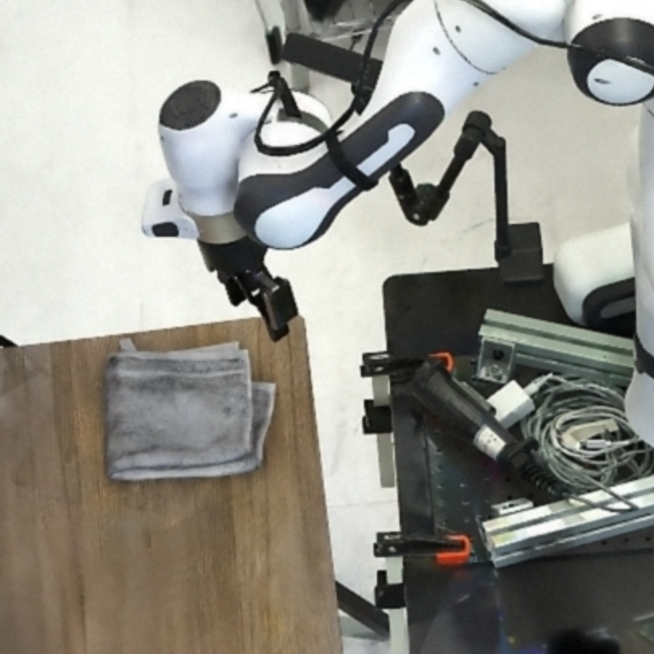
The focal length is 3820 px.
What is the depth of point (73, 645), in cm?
427.3
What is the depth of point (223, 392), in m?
4.473
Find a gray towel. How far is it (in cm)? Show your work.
Location: (229, 414)
Edges: (105, 409), (273, 409)
Size in the image = 273 - 105 = 168 px
True size ≈ 19.6 cm
Depth = focal length · true size / size in the image = 3820 · 19.6 / 168 = 445.7 cm
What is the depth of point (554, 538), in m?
4.293
